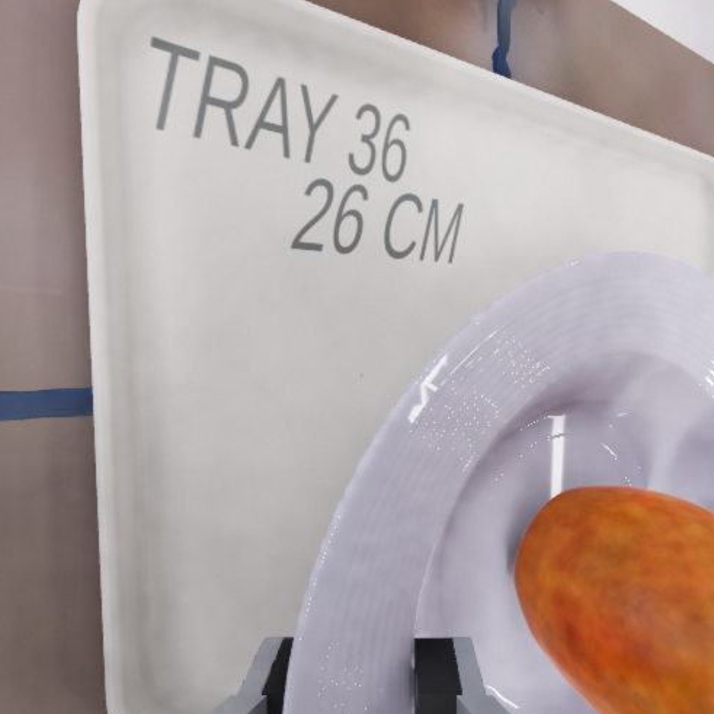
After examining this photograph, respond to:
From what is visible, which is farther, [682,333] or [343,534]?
[682,333]

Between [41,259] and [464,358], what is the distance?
0.452 ft

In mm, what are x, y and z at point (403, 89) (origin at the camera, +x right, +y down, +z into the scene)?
(24, -121, 161)

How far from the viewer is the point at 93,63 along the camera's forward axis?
119 mm

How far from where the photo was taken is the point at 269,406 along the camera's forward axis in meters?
0.145

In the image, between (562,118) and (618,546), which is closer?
(618,546)

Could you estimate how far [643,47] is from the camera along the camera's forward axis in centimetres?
21.5

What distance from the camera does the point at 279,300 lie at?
14.6 cm

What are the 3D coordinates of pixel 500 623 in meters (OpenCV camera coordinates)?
(0.056, 0.099, 0.123)

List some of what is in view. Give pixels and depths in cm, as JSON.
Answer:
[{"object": "orange", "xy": [639, 615], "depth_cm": 7.6}]

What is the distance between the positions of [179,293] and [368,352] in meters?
0.075

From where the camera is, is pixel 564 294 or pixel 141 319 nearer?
pixel 564 294

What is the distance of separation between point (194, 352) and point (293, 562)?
92 mm

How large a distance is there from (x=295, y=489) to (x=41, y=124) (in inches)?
5.94

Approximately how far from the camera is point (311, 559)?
0.490 ft

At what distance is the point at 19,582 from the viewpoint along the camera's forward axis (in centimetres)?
12.7

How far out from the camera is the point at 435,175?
16.6 cm

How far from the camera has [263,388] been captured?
0.144 meters
